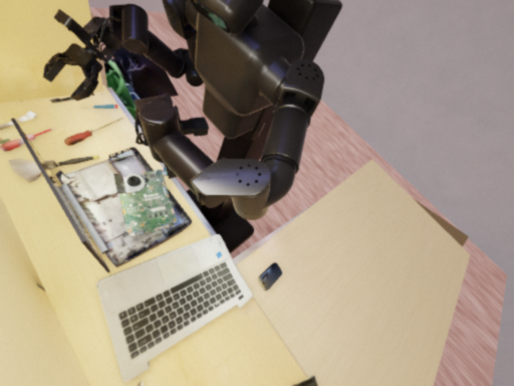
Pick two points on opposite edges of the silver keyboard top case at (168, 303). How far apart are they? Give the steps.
Actual size ≈ 22.9 cm
Edges: (145, 261), (187, 336)
Size in pixels = sqrt((187 - 145)^2 + (336 - 261)^2) = 86 px
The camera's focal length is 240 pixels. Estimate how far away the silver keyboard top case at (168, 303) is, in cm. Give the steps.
Depth = focal length * actual size / size in pixels = 240 * 22.9 / 86 = 63.9 cm
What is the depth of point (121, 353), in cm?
54.5
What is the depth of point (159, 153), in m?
0.517
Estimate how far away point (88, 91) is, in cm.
74.6
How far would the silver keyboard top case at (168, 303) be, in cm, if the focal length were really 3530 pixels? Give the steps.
Depth = focal length * actual size / size in pixels = 3530 * 22.9 / 86 = 940.0 cm
